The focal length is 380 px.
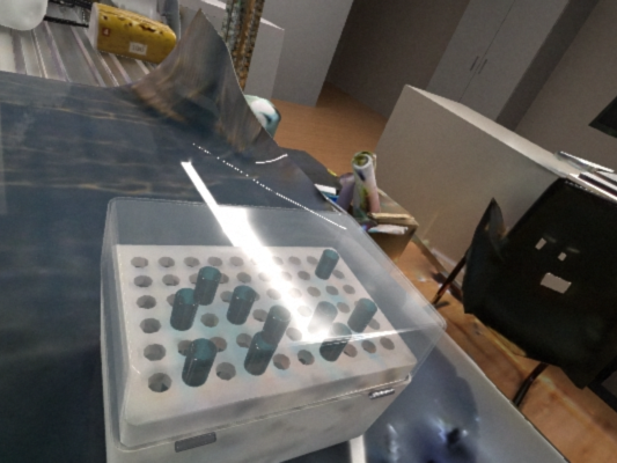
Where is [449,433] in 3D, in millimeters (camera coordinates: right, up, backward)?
(78, -112, -211)

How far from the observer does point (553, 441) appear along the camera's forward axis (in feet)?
4.204

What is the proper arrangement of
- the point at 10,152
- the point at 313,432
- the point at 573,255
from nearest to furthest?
the point at 313,432 → the point at 10,152 → the point at 573,255

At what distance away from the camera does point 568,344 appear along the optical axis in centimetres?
116.5

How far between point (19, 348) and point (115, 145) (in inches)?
9.14

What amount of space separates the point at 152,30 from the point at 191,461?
64.1cm

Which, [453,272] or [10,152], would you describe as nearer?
[10,152]

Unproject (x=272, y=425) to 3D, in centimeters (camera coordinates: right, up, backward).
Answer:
(-1.3, -6.9, -13.5)

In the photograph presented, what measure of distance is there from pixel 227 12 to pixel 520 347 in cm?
136.3

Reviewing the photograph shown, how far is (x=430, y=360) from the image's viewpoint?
257 mm

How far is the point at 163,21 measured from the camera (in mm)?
1602

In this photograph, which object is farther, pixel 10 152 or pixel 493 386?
pixel 10 152

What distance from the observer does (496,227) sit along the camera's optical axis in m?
1.411

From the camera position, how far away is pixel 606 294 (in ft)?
3.600

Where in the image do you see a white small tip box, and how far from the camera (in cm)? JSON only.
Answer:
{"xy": [316, 321], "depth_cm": 12.6}

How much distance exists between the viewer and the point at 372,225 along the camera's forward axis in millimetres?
1447

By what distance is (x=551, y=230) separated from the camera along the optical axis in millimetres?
1237

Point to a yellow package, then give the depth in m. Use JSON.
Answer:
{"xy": [153, 49], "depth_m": 0.603}

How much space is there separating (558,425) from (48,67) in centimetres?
174.3
